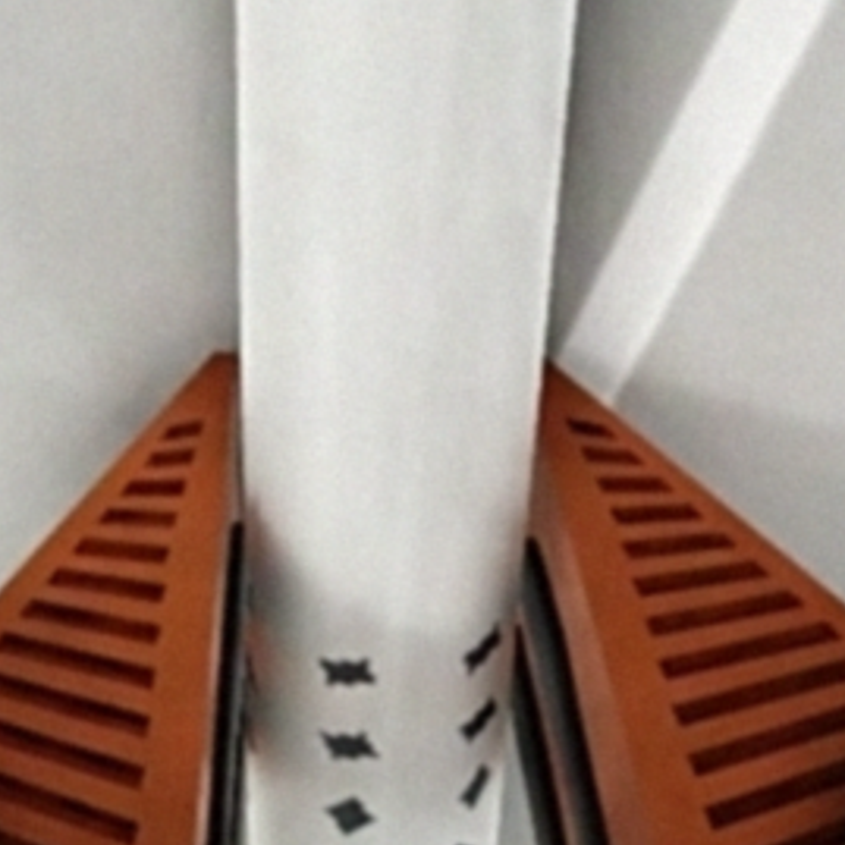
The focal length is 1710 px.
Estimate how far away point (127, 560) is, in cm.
9.5
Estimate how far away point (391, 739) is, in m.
0.105
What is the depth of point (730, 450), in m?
0.121
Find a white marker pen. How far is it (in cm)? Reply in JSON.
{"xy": [428, 39], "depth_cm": 8.1}
